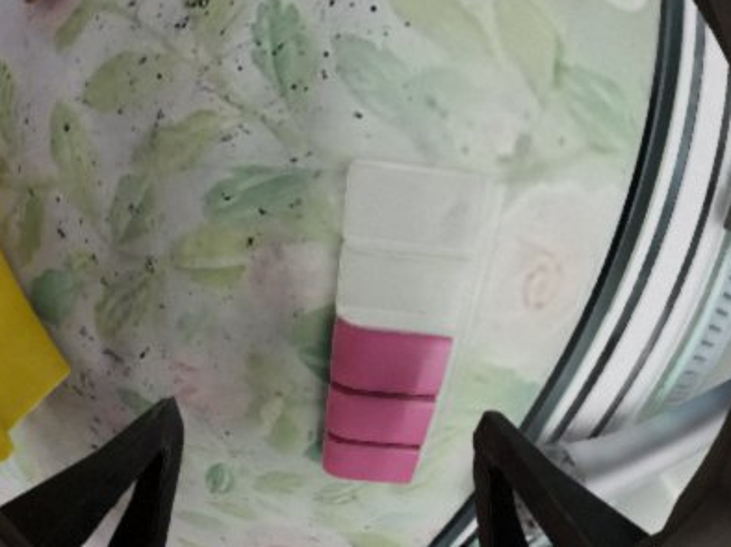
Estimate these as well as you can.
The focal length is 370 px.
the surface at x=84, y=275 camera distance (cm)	14.5
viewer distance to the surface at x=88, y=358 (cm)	16.2
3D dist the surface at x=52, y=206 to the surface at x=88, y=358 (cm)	8.7
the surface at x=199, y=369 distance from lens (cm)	16.1
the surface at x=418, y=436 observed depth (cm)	15.0
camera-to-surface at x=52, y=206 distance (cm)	13.3
